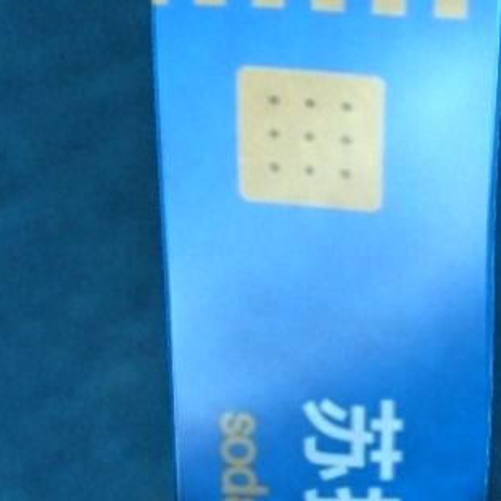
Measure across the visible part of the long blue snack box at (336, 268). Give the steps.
Actual size ≈ 4.9 cm
Endpoints: (164, 268), (494, 268)
Size in pixels = 494 − 164 = 330 px
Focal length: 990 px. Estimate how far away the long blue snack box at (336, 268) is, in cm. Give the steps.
Depth = focal length × actual size / size in pixels = 990 × 4.9 / 330 = 14.7 cm
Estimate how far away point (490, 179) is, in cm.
14.4
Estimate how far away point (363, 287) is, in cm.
14.8
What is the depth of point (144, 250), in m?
0.265
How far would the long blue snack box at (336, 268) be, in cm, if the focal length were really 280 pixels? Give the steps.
Depth = focal length × actual size / size in pixels = 280 × 4.9 / 330 = 4.2 cm
